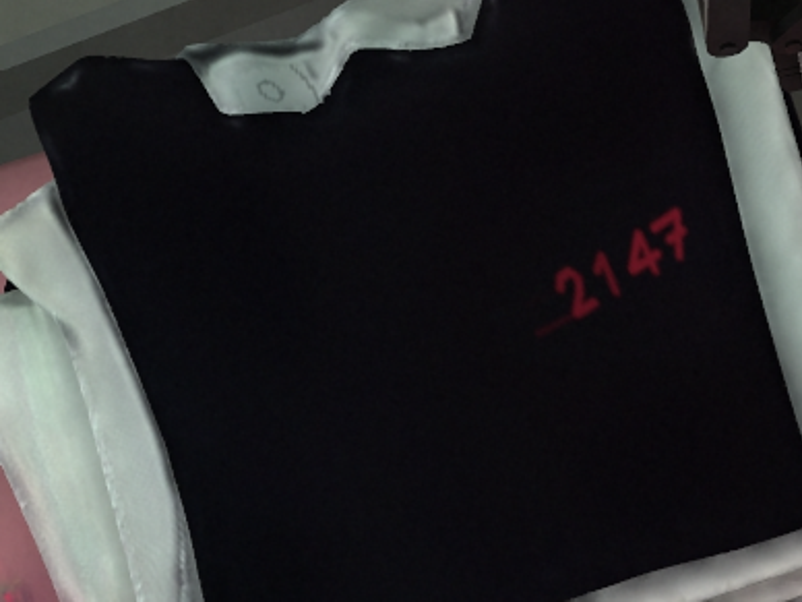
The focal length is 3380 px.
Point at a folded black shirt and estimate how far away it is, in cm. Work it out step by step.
Position in the image: (383, 315)
Edge pixels: (144, 391), (735, 197)
Span in the image = sqrt((735 - 144)**2 + (391 - 197)**2) = 622 px
Real span ~ 21.3 cm
Distance = focal length * real span / span in the image = 3380 * 21.3 / 622 = 115.7 cm
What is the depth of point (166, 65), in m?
1.20
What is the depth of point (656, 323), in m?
1.16
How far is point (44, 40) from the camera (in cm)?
197.0
